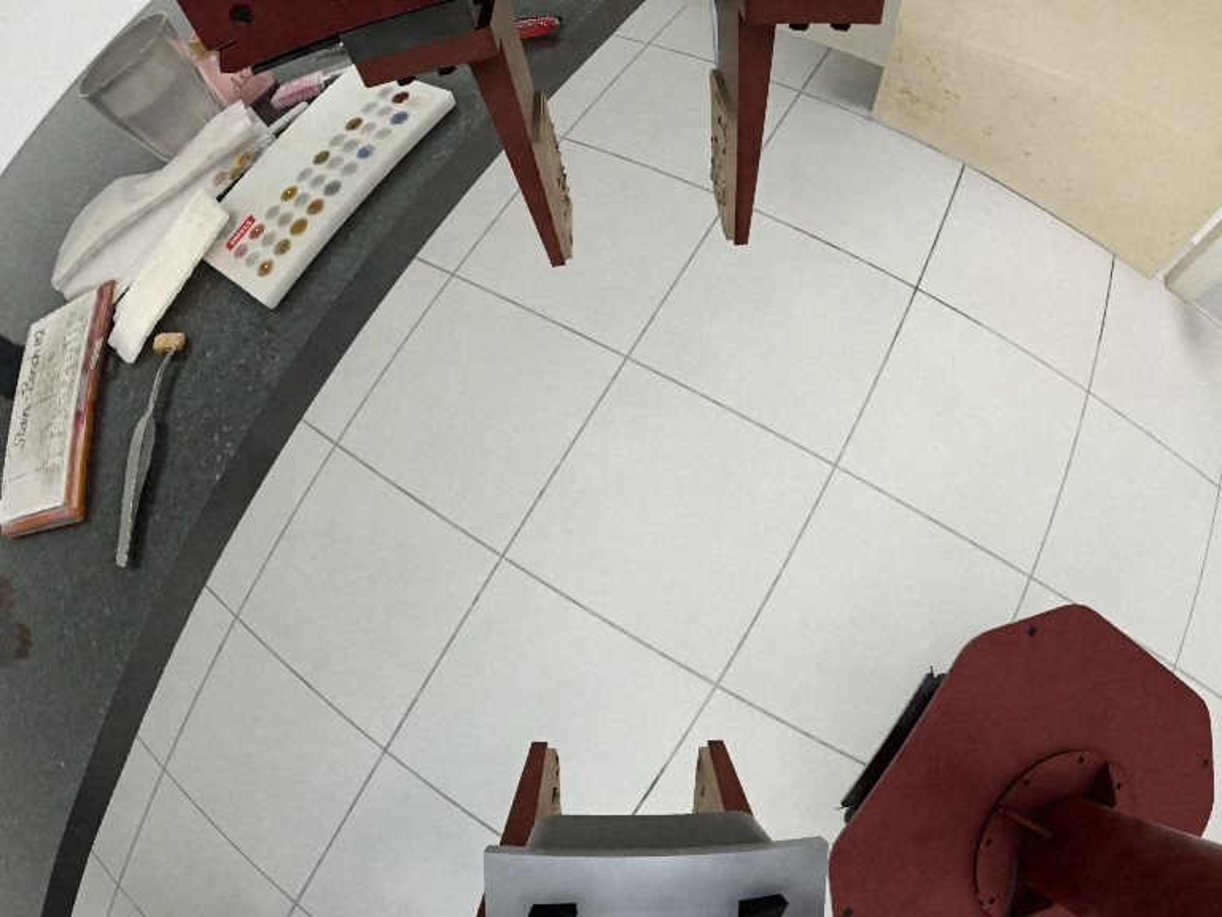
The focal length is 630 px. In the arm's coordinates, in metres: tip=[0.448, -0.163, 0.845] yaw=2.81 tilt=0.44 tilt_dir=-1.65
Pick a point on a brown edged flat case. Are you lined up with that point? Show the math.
Brown edged flat case: at (29, 475)
Going straight down, the gripper lands at: (679, 658)
Offset right in the image ≈ -0.361 m
Offset up in the image ≈ 0.100 m
Image right, in the arm's axes = (cos(yaw), sin(yaw)) = (cos(2.81), sin(2.81)) = (-0.946, 0.326)
Image up, in the arm's axes = (-sin(yaw), cos(yaw)) = (-0.326, -0.946)
Move = offset right · image right + offset up · image up = -0.361 · (-0.946, 0.326) + 0.100 · (-0.326, -0.946) = (0.309, -0.212) m
New position = tip + move = (0.448, -0.163) + (0.309, -0.212) = (0.757, -0.375) m
Length of the move = √(0.309² + (-0.212)²) = 0.375 m
Lined up (within 0.02 m)? 0.375 ≥ 0.02, so no
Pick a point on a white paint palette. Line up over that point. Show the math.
White paint palette: at (304, 209)
Going straight down, the gripper lands at: (679, 658)
Offset right in the image ≈ -0.171 m
Offset up in the image ≈ 0.238 m
Image right, in the arm's axes = (cos(yaw), sin(yaw)) = (cos(2.81), sin(2.81)) = (-0.946, 0.326)
Image up, in the arm's axes = (-sin(yaw), cos(yaw)) = (-0.326, -0.946)
Move = offset right · image right + offset up · image up = -0.171 · (-0.946, 0.326) + 0.238 · (-0.326, -0.946) = (0.084, -0.281) m
New position = tip + move = (0.448, -0.163) + (0.084, -0.281) = (0.532, -0.444) m
Length of the move = √(0.084² + (-0.281)²) = 0.293 m
Lined up before the move (within 0.02 m)? 0.293 ≥ 0.02, so no
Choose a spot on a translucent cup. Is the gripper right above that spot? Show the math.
Translucent cup: at (169, 85)
Going straight down, the gripper lands at: (679, 658)
Offset right in the image ≈ -0.268 m
Offset up in the image ≈ 0.322 m
Image right, in the arm's axes = (cos(yaw), sin(yaw)) = (cos(2.81), sin(2.81)) = (-0.946, 0.326)
Image up, in the arm's axes = (-sin(yaw), cos(yaw)) = (-0.326, -0.946)
Move = offset right · image right + offset up · image up = -0.268 · (-0.946, 0.326) + 0.322 · (-0.326, -0.946) = (0.149, -0.392) m
New position = tip + move = (0.448, -0.163) + (0.149, -0.392) = (0.597, -0.555) m
Length of the move = √(0.149² + (-0.392)²) = 0.419 m
Lined up (within 0.02 m)? 0.419 ≥ 0.02, so no
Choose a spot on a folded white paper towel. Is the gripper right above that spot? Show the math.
Folded white paper towel: at (129, 325)
Going straight down, the gripper lands at: (679, 658)
Offset right in the image ≈ -0.290 m
Offset up in the image ≈ 0.189 m
Image right, in the arm's axes = (cos(yaw), sin(yaw)) = (cos(2.81), sin(2.81)) = (-0.946, 0.326)
Image up, in the arm's axes = (-sin(yaw), cos(yaw)) = (-0.326, -0.946)
Move = offset right · image right + offset up · image up = -0.290 · (-0.946, 0.326) + 0.189 · (-0.326, -0.946) = (0.213, -0.273) m
New position = tip + move = (0.448, -0.163) + (0.213, -0.273) = (0.661, -0.436) m
Length of the move = √(0.213² + (-0.273)²) = 0.346 m
Lined up (within 0.02 m)? 0.346 ≥ 0.02, so no
